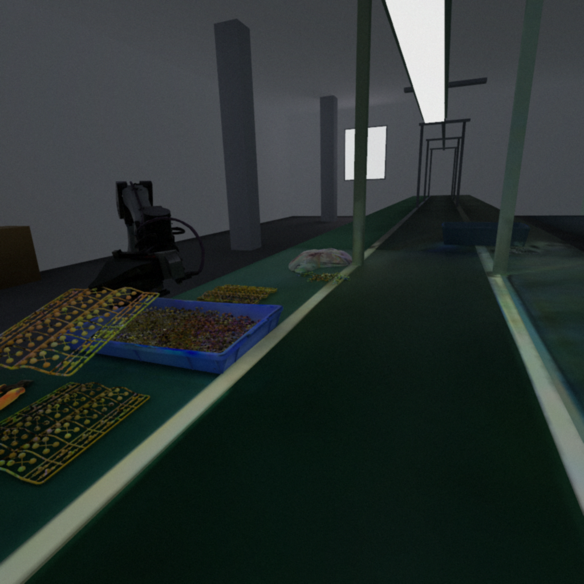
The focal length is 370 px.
the plastic runner located at x=20, y=336 distance from lens (millimetres): 571
point x=220, y=502 z-depth (millimetres): 453
nearest pick (point x=530, y=559, point x=338, y=436): point x=530, y=559
point x=238, y=507 camera depth (millimetres): 445
point x=557, y=292 depth from viewpoint (millimetres): 1257
true distance point x=238, y=507 to the plastic runner located at x=20, y=336 (millimetres): 425
point x=204, y=546 depth (from camera) (millimetres): 398
